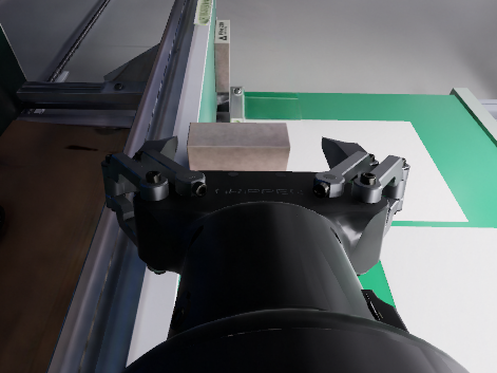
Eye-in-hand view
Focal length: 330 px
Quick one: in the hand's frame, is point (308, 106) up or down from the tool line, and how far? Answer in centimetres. down 6.7 centimetres
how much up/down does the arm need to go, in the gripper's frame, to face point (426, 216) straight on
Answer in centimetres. down 17.2 centimetres
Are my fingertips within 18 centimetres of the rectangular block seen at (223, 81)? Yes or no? no
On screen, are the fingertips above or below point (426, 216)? above
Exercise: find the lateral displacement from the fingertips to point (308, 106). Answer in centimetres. right 13.0 centimetres
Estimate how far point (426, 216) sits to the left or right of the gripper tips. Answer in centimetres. right 25.5 centimetres
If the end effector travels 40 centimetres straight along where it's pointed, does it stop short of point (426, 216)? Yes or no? no
